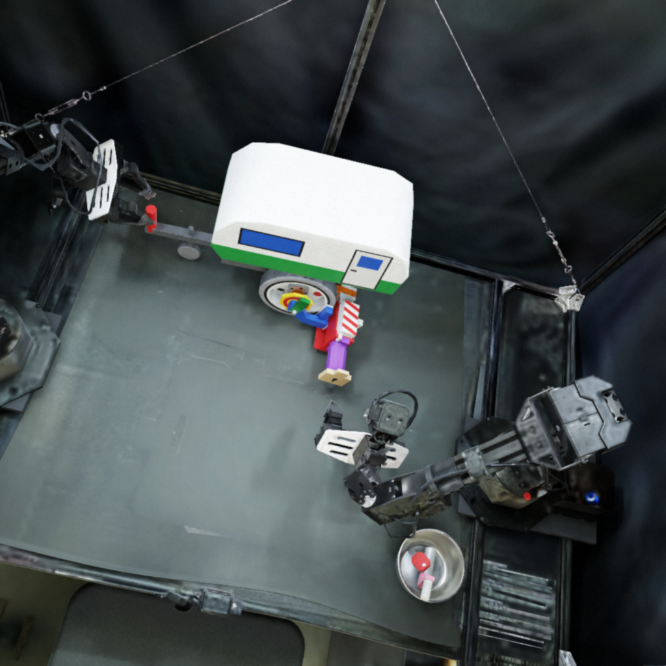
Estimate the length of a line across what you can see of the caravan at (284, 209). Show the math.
Real span ≈ 29.3 cm
Endpoints: (262, 300), (299, 148)
Span in the image = √((299 − 262)² + (300 − 148)²) = 156 px
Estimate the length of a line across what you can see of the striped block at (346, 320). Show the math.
Real span ≈ 6.8 cm
Endpoints: (345, 336), (349, 301)
Span in the image = √((349 − 345)² + (336 − 301)²) = 35 px
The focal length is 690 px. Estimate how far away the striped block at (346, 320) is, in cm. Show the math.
Depth = focal length × real span / span in the image = 690 × 6.8 / 35 = 134.1 cm
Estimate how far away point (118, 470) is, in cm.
115.4
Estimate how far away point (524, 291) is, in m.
1.498
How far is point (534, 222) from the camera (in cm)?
133.3
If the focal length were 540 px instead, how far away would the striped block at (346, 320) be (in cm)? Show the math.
Depth = focal length × real span / span in the image = 540 × 6.8 / 35 = 104.9 cm
